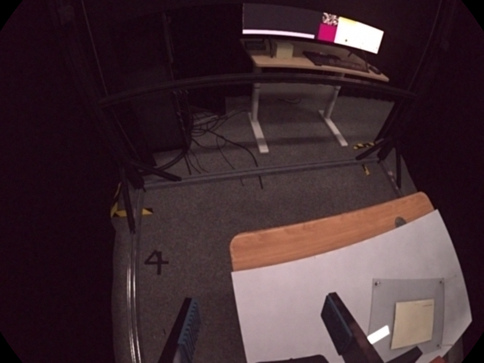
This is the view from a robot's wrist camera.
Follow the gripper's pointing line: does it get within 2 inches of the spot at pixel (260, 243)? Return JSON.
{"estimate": false}
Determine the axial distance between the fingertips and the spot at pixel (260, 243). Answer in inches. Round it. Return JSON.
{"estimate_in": 13}
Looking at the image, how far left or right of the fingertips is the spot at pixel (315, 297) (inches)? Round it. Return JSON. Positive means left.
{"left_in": -6}
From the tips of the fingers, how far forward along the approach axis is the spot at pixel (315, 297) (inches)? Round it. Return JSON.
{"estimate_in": 9}
